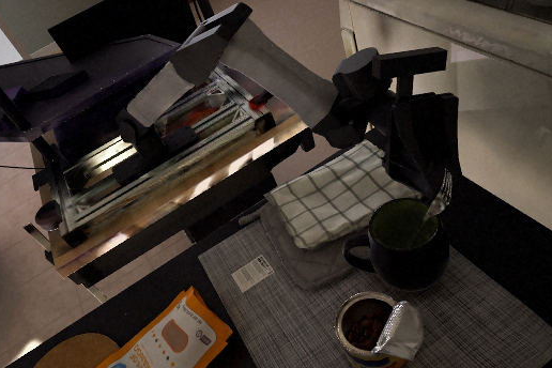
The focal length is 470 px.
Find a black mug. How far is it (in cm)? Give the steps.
Location: (401, 218)
Edges: (369, 223), (448, 265)
Apparent size = sqrt((448 - 369)^2 + (265 - 223)^2) = 89 px
Real size: about 11.3 cm
Distance from the camera = focal length * real size / apparent size = 470 * 11.3 / 89 = 59.7 cm
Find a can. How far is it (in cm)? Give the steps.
Location: (373, 363)
Edges: (335, 334), (423, 334)
Apparent size = 423 - 335 = 88 px
Real size: about 10.2 cm
Distance from the camera = focal length * real size / apparent size = 470 * 10.2 / 88 = 54.5 cm
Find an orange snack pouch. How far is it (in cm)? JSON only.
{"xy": [169, 334], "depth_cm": 67.5}
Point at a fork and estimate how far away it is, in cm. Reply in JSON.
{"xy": [437, 204], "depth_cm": 58.9}
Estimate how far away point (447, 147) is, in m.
0.582
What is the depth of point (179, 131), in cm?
106.1
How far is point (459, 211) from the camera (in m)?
0.716
